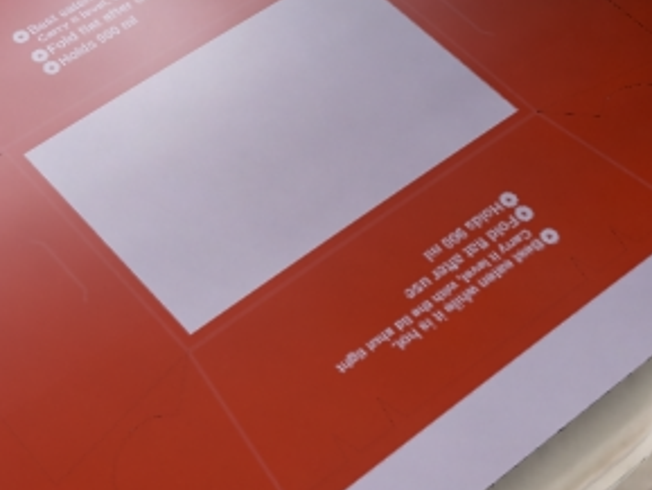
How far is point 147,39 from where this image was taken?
25.93 inches

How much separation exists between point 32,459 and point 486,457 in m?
0.151

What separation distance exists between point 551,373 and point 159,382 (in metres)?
0.135

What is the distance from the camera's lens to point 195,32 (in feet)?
2.172

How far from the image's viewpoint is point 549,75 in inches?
25.94

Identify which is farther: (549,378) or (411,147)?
(411,147)

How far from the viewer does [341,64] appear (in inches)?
25.85

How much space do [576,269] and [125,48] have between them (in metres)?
0.198

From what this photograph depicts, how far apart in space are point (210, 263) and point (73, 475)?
9.6 centimetres

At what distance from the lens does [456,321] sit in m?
0.590

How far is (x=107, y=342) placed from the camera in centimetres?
57.6

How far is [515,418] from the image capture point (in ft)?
1.865

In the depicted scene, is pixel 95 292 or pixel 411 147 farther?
pixel 411 147

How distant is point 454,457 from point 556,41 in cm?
19.5

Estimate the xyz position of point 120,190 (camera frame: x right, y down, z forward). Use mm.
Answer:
(-77, -20, 614)

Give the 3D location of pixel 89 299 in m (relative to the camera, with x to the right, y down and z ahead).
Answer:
(-0.084, 0.019, 0.586)

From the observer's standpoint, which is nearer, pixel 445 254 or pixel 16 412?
pixel 16 412

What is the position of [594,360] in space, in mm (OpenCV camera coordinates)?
(93, 40, 584)

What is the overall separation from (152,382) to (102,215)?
0.242ft

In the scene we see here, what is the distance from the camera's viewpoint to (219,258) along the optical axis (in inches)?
23.59

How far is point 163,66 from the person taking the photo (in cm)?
65.1
